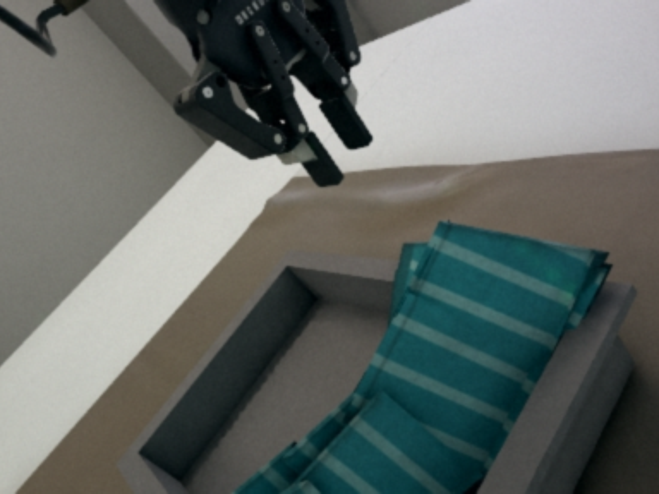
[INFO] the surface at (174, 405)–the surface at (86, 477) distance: 240 mm.
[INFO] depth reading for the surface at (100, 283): 1294 mm.
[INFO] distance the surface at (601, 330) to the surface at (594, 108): 335 mm.
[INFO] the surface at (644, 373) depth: 334 mm.
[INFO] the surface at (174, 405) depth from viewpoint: 526 mm.
